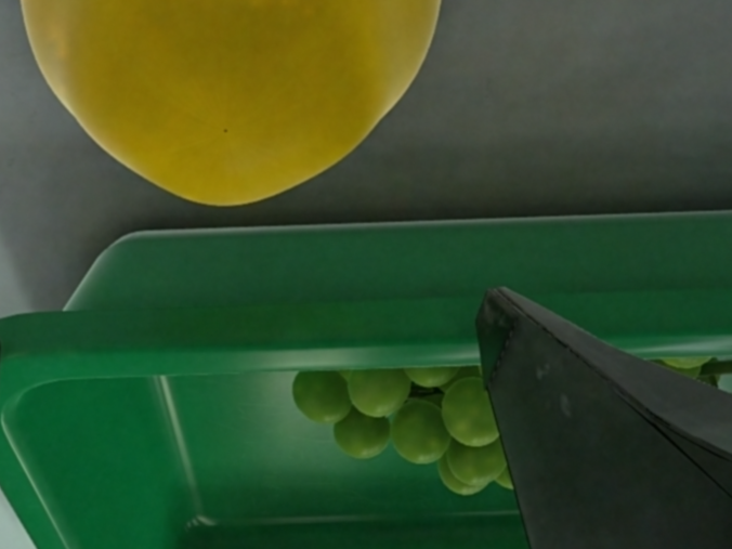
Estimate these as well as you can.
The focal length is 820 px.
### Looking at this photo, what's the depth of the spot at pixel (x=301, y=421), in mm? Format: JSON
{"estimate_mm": 321}

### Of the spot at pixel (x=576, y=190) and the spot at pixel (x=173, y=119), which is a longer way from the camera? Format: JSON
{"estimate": "spot at pixel (x=576, y=190)"}

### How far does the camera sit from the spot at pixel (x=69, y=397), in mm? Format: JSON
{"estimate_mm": 230}

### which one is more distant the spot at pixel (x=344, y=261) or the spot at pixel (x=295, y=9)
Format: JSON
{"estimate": "spot at pixel (x=344, y=261)"}

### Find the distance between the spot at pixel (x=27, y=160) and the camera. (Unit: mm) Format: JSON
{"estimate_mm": 219}

